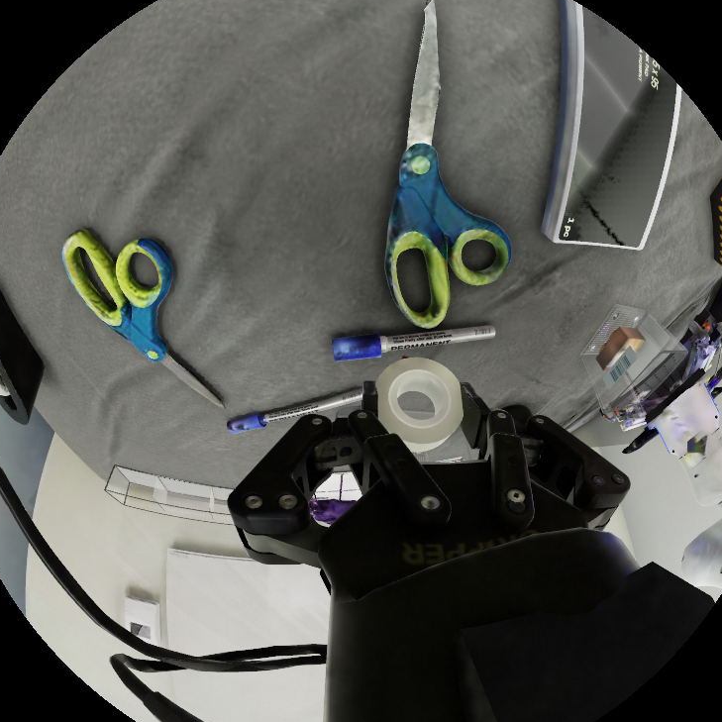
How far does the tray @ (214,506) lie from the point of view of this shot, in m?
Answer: 0.436 m, roughly.
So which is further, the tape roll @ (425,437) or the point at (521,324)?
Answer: The point at (521,324) is farther.
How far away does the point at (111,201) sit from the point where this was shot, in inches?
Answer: 4.4 in from the camera.
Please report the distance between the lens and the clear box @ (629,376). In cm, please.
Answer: It's 19.3 cm away.
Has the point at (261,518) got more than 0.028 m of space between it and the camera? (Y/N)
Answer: Y
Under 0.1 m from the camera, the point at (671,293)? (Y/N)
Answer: N
